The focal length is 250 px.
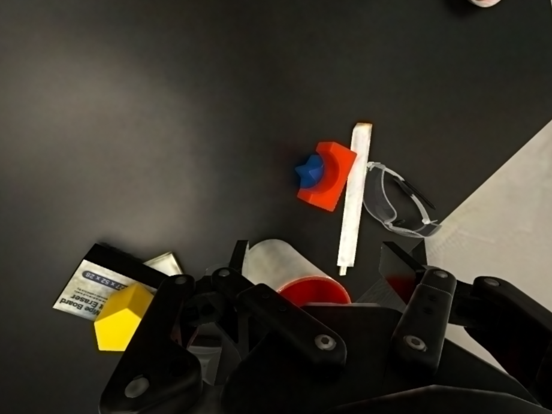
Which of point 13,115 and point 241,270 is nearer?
point 241,270

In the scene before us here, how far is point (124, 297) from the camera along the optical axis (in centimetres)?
21.2

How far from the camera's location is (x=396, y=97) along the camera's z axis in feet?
1.028

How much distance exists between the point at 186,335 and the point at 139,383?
0.150 feet

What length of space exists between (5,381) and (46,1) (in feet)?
1.190

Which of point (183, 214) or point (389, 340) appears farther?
point (183, 214)

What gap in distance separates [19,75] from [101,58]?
0.213ft

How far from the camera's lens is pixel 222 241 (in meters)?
0.287

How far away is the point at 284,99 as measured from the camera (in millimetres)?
271

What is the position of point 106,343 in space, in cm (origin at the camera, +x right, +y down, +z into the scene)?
(-13.6, 10.9, 19.6)

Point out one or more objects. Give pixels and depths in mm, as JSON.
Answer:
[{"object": "arch block", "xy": [329, 194], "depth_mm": 236}, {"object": "eraser box", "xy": [106, 263], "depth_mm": 225}, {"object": "clear safety glasses", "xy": [386, 212], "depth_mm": 308}, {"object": "long white strip", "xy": [356, 189], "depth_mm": 317}, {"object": "blue star block", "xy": [314, 169], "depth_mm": 257}]

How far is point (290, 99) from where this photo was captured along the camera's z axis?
0.895 ft

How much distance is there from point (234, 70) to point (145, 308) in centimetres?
24.1

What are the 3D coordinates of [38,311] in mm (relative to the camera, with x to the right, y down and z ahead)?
(-239, 105, 245)

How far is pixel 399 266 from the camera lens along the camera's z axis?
138 millimetres

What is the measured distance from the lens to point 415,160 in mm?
345

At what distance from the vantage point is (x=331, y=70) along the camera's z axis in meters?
0.279

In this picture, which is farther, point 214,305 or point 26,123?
point 26,123
